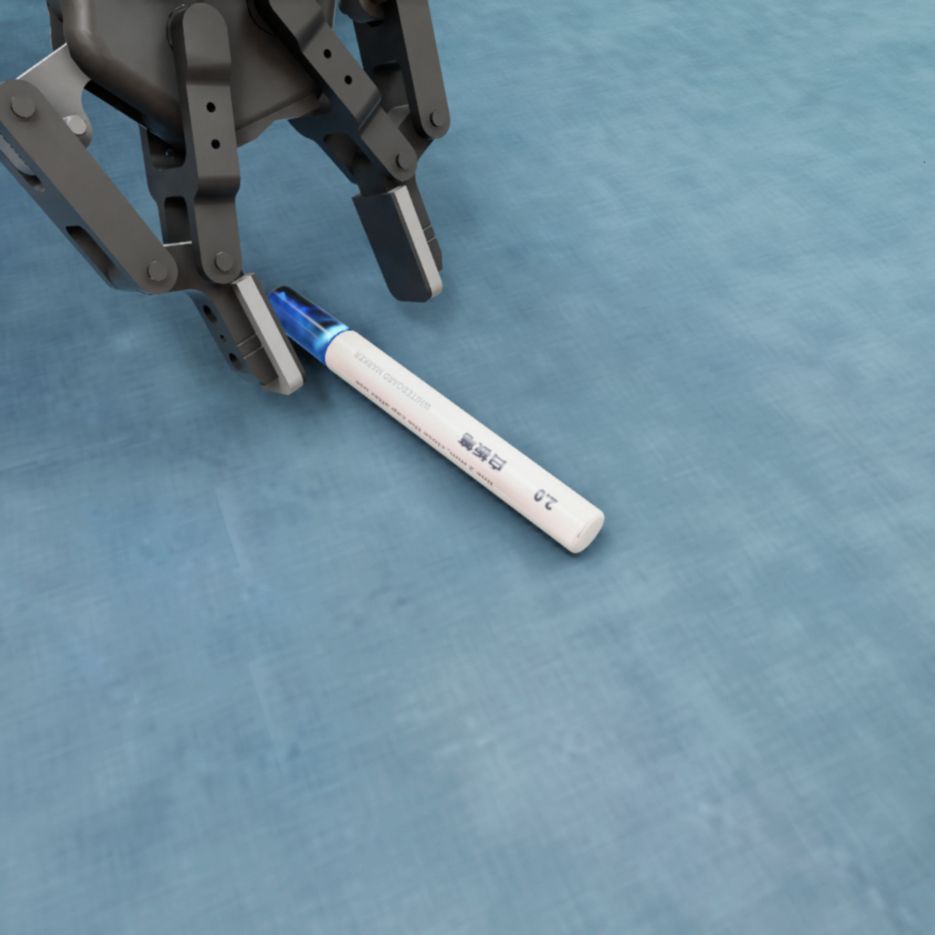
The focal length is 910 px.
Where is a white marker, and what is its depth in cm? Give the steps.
Location: (376, 372)
Opposite edges: (448, 459), (477, 420)
Size in pixels = sqrt((477 - 448)^2 + (459 - 420)^2) = 49 px
Real size: about 1.5 cm
Depth = focal length * real size / size in pixels = 910 * 1.5 / 49 = 27.9 cm
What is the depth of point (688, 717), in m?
0.239
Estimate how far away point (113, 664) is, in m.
0.244
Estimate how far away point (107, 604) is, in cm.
25.5
